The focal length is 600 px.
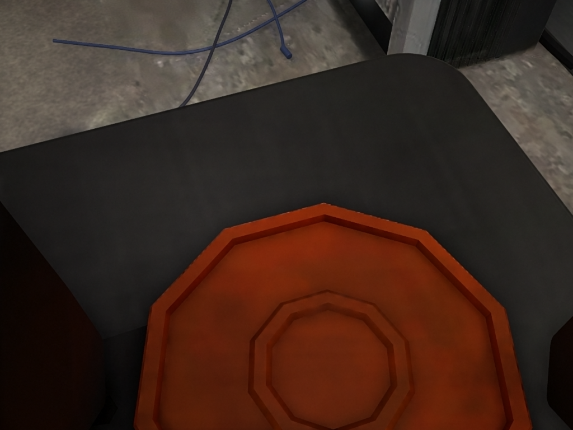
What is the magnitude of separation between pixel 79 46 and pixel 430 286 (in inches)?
51.39

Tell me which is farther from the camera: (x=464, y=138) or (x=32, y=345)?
(x=464, y=138)

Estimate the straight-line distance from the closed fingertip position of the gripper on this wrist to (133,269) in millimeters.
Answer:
53

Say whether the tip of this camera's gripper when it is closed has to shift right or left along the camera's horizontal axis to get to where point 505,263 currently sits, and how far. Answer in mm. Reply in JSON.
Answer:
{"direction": "right", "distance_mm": 42}

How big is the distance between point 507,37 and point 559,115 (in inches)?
7.34

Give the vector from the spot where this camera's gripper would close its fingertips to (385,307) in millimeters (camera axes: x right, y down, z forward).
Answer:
(11, -9, 4)

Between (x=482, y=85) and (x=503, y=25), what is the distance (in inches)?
4.75

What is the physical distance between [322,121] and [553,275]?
0.219 feet

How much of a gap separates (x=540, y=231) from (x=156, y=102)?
1.11 metres

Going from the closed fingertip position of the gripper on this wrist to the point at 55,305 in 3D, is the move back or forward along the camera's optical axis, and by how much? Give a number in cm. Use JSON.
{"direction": "back", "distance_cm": 2.1}

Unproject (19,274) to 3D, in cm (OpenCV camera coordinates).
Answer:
(-3.1, 0.7, 6.9)

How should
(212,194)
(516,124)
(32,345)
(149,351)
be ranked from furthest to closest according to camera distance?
1. (516,124)
2. (212,194)
3. (149,351)
4. (32,345)

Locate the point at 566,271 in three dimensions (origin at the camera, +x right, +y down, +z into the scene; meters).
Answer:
(0.062, 0.012, 0.131)

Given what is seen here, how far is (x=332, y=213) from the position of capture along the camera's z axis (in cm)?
11.2

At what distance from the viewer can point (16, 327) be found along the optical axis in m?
0.07

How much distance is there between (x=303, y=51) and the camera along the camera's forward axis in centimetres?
126.8

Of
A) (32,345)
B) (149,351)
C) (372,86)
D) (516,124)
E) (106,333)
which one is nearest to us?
(32,345)

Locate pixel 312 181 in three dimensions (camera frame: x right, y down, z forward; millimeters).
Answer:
(6, -8, 145)

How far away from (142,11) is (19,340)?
1.38 meters

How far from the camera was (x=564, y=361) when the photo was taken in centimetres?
9.3

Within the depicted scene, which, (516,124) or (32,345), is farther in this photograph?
(516,124)

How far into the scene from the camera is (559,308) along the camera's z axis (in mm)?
126

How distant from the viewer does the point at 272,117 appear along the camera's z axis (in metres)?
0.16

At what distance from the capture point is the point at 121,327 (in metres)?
0.12

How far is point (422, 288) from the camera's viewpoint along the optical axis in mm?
105

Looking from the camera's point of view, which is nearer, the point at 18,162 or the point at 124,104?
the point at 18,162

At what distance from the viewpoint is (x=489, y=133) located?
0.15 m
